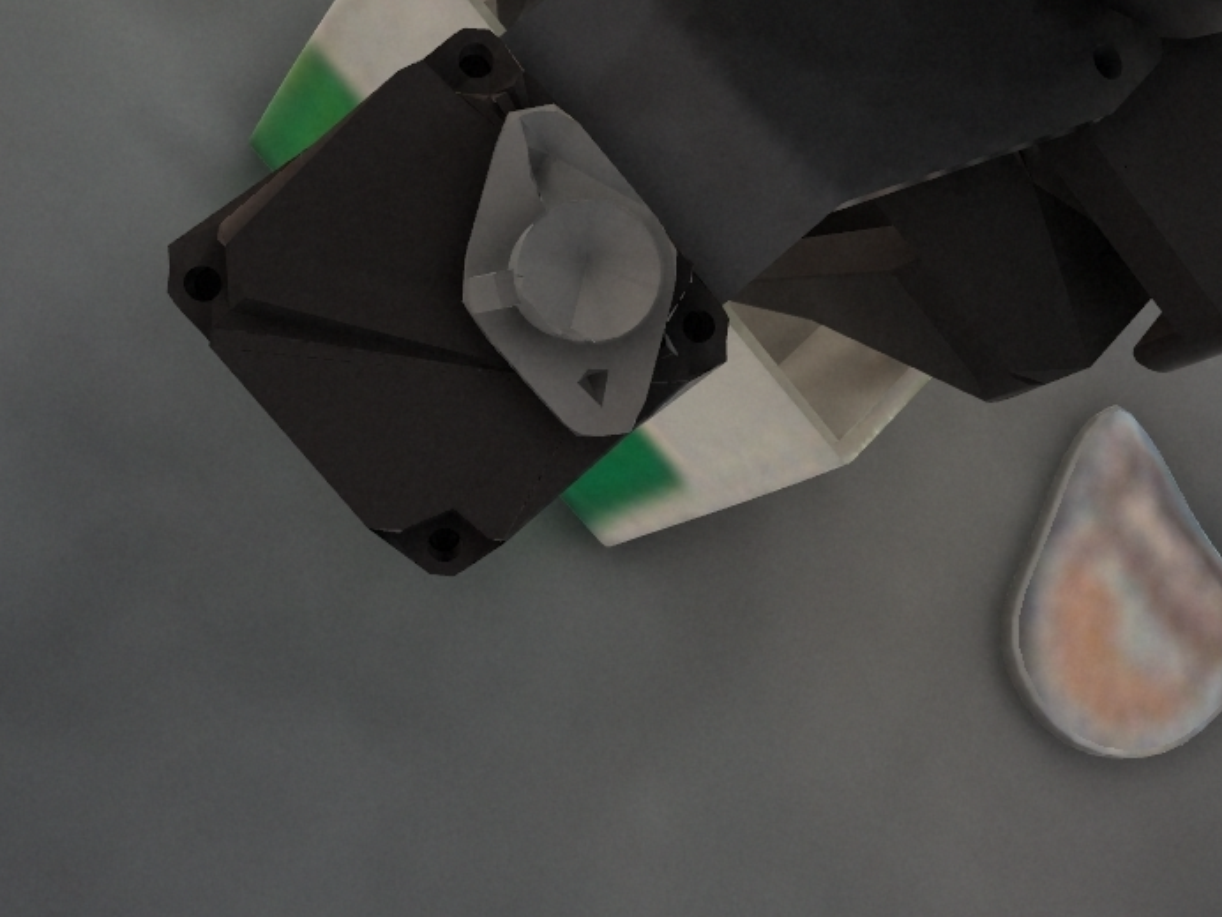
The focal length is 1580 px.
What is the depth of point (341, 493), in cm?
9.4
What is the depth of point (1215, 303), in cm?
14.6
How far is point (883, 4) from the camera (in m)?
0.127
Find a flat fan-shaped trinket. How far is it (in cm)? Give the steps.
Position in the image: (1101, 591)
Endpoints: (1043, 505), (1195, 734)
Apparent size = sqrt((1195 - 1043)**2 + (734 - 505)**2) = 275 px
Real size ~ 5.6 cm
Distance = focal length * real size / apparent size = 1580 * 5.6 / 275 = 32.2 cm
